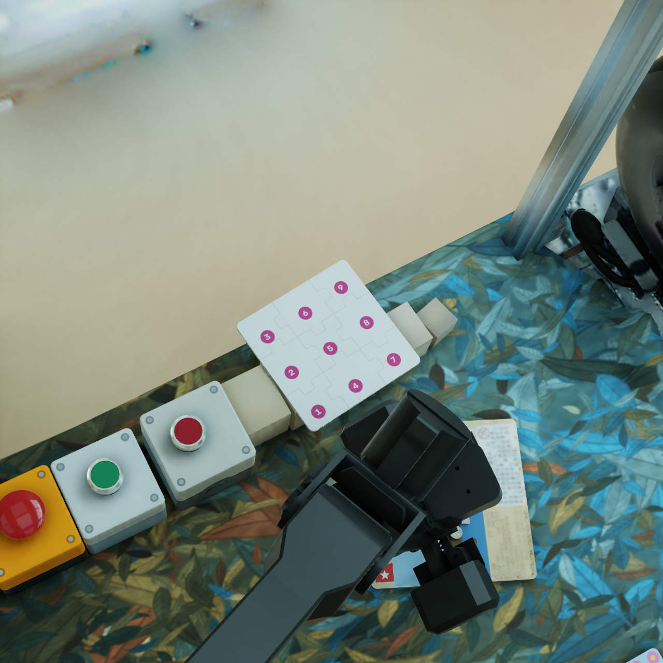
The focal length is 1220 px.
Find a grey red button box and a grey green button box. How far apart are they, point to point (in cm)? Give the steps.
Grey red button box: at (183, 445), depth ≈ 99.3 cm
Grey green button box: at (109, 470), depth ≈ 98.7 cm
Gap in the image plane ≈ 6.2 cm
Depth gap = 99.3 − 98.7 = 0.6 cm
Total distance = √(gap in the image plane² + depth gap²) = √(6.2² + 0.6²) = 6.2 cm
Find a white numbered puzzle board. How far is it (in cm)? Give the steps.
Position in the image: (318, 330)
Edge pixels: (290, 290), (366, 397)
Size in the image = √((366 − 290)² + (397 − 290)²) = 131 px
Physical size ≈ 11.9 cm
Depth = focal length × physical size ÷ size in the image = 1220 × 11.9 ÷ 131 = 110.8 cm
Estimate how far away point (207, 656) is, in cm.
73.3
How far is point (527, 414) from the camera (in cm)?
112.1
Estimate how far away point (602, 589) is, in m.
1.067
